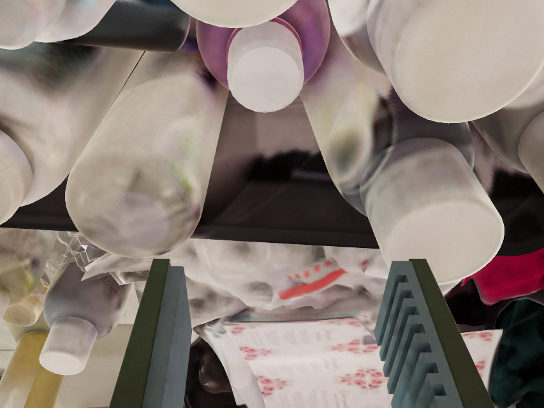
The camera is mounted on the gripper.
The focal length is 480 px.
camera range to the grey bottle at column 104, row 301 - 0.336m
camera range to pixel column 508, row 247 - 0.235m
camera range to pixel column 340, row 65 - 0.211m
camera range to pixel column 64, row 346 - 0.307m
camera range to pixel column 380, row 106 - 0.177m
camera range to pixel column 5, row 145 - 0.151m
